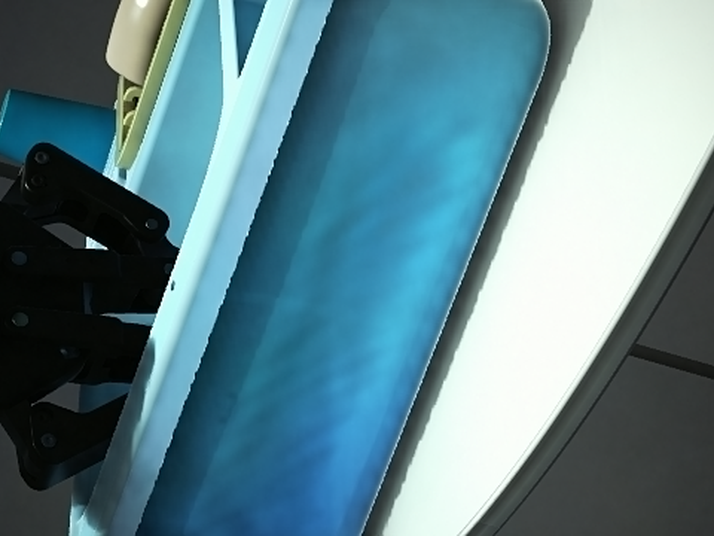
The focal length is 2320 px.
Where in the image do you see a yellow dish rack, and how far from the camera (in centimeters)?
(133, 133), 99.3 centimeters

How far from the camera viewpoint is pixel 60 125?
1.081 meters

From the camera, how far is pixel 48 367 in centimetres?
83.6

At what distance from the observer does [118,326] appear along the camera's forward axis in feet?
2.771

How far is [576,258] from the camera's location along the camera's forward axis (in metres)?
0.690

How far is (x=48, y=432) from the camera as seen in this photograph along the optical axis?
820 millimetres

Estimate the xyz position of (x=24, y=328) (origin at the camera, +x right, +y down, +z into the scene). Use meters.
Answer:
(-0.119, 0.022, 0.832)

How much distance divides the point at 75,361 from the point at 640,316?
0.273 metres

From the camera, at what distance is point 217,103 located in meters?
0.978

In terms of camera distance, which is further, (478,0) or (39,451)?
(39,451)

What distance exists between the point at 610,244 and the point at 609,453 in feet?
3.880

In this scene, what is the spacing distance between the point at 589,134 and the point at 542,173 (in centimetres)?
4.3

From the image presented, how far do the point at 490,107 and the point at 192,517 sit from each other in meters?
0.182

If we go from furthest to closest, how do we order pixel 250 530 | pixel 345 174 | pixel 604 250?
pixel 250 530, pixel 345 174, pixel 604 250

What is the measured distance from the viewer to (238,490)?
0.821m

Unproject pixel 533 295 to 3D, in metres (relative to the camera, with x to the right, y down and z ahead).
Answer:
(0.055, 0.009, 0.723)

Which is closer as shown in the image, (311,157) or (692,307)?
(311,157)

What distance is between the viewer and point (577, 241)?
69.3 centimetres
